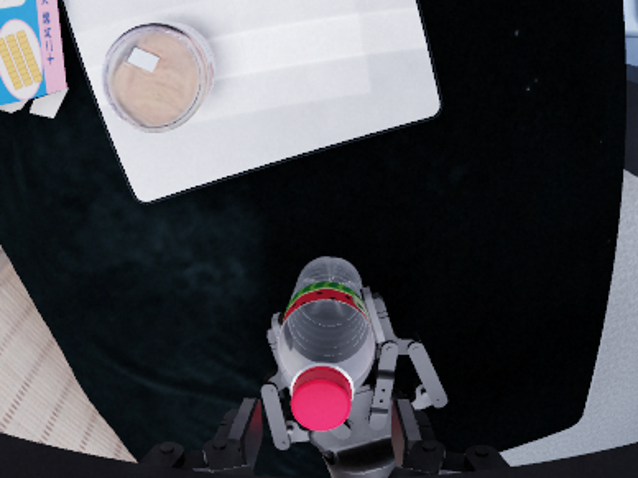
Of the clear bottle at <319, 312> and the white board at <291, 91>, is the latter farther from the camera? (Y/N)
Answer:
Y
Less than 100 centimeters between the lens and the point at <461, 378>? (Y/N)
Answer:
Y
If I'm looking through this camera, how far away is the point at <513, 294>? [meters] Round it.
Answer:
0.52 meters
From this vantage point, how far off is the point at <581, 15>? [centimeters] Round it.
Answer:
37 centimeters
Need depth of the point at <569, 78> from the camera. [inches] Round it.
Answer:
16 inches
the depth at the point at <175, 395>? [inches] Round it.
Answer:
22 inches
